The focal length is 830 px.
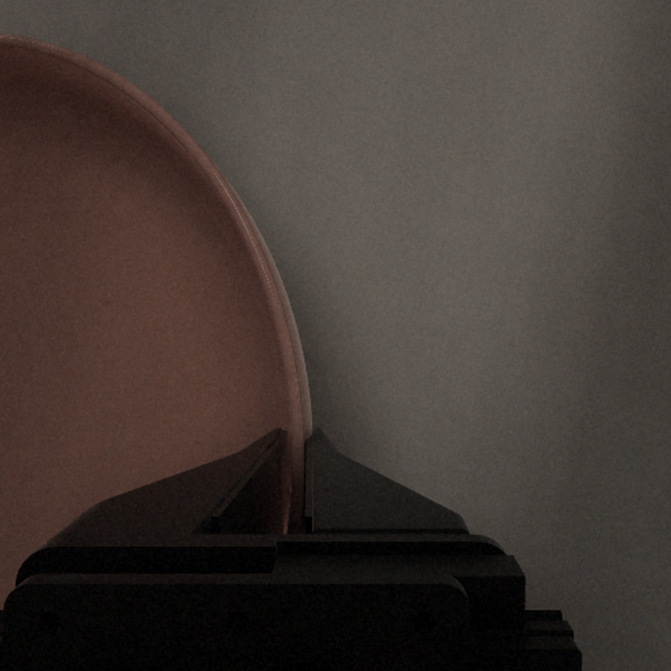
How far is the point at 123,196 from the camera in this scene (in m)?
0.21

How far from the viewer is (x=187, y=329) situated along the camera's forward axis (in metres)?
0.21

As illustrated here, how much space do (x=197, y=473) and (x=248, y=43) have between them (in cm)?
14.2

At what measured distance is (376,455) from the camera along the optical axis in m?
0.23

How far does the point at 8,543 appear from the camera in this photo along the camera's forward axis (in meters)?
0.23

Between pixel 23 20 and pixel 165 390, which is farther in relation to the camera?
pixel 23 20

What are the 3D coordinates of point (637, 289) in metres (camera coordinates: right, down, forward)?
(0.073, -0.011, 0.197)

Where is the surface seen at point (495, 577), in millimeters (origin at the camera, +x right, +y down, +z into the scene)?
(18, 27, 94)

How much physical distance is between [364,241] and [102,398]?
80mm

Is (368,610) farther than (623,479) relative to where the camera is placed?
No

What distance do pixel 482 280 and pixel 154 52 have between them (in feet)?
0.40

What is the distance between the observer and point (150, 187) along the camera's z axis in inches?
8.25

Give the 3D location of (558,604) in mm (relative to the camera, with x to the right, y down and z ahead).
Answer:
(58, 70, 215)

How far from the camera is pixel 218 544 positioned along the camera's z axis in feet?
0.33

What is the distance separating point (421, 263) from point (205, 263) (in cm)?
5.7

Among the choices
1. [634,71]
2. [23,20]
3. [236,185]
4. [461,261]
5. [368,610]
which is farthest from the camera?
[23,20]

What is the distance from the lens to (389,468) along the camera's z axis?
231 millimetres

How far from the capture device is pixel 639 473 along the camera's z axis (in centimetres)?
20.2

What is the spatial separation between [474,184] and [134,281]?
0.296 feet

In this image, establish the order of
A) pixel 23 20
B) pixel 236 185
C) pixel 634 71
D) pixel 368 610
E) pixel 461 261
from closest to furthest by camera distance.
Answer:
pixel 368 610 < pixel 634 71 < pixel 461 261 < pixel 236 185 < pixel 23 20

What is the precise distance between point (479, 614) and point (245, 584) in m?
0.03

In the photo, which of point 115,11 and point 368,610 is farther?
point 115,11

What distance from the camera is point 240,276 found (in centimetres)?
19.8
